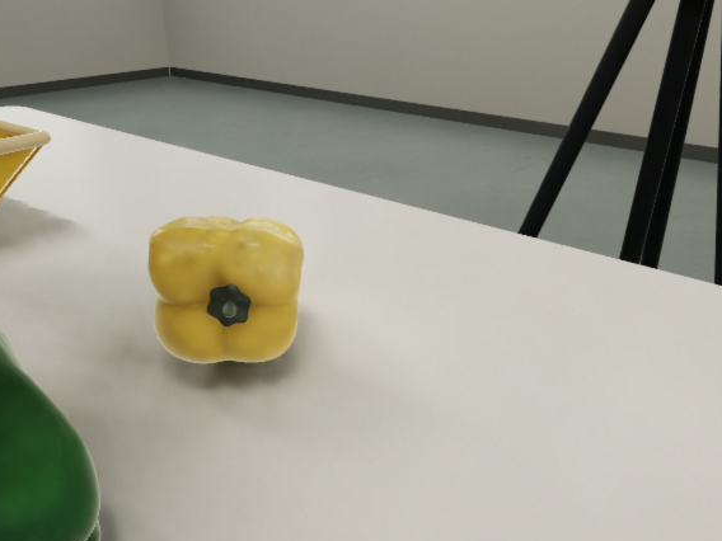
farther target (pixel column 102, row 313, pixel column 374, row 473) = Pixel column 102, row 313.
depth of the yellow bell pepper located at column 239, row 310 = 242 millimetres.
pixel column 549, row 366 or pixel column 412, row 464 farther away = Pixel column 549, row 366.
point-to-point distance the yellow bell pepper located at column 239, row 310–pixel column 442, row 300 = 138 millimetres.
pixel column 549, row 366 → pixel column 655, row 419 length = 51 millimetres.
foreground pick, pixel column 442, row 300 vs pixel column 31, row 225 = Pixel column 442, row 300.
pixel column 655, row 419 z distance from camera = 251 millimetres.
